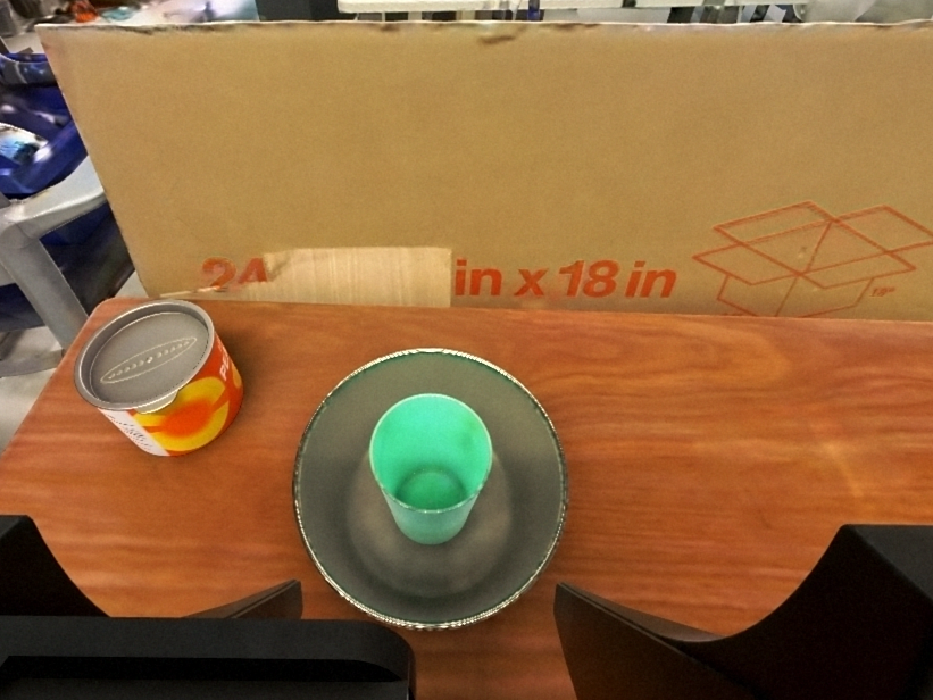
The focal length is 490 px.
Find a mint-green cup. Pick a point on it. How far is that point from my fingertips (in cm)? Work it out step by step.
Where the fingertips would meet: at (428, 593), depth ≈ 14.3 cm
Mint-green cup: at (427, 478), depth ≈ 25.1 cm
Forward = object depth - fingertip depth = 25.1 - 14.3 = 10.8 cm
Right of the fingertips ≈ 0.0 cm
Down from the fingertips ≈ 1.0 cm
Straight-line distance = √(forward² + right² + down²) = √(10.8² + 0.0² + 1.0²) = 10.8 cm
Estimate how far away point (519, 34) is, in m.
0.26
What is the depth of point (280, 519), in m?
0.24
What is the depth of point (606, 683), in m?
0.10
